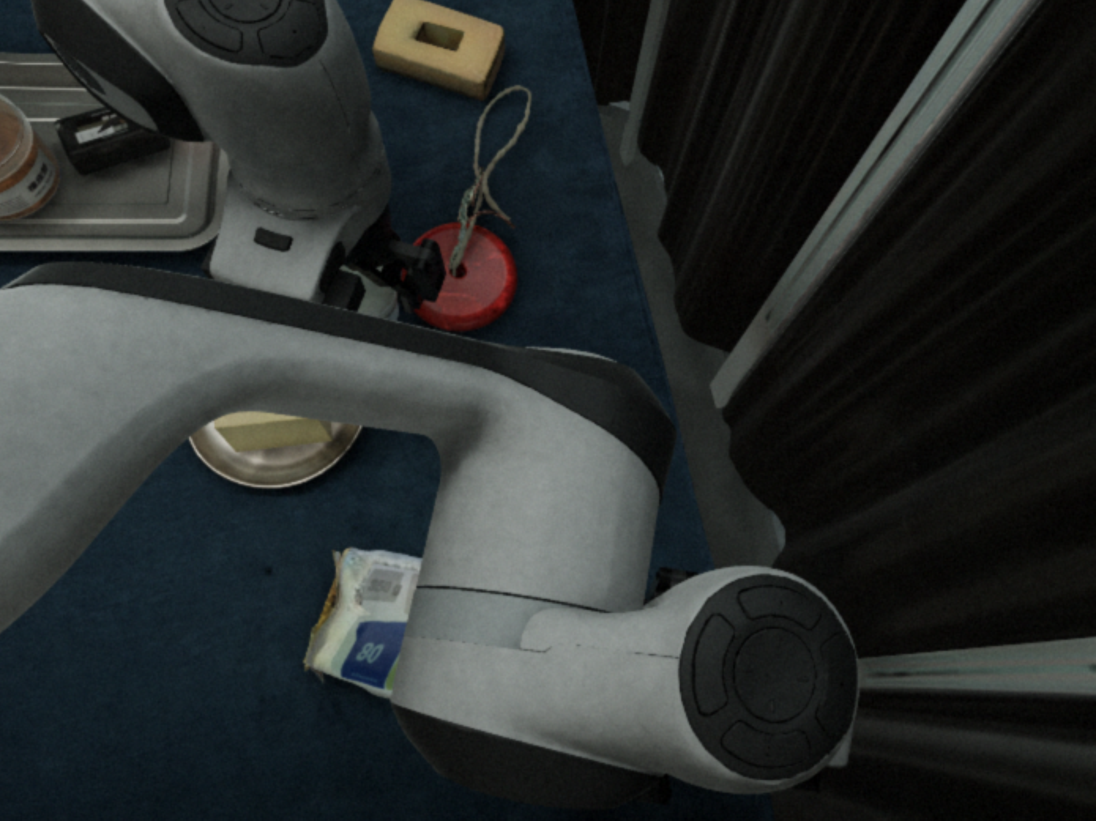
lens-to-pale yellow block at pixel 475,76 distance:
827 millimetres
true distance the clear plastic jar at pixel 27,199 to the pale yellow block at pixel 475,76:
375 millimetres
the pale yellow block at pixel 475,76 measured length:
112 millimetres
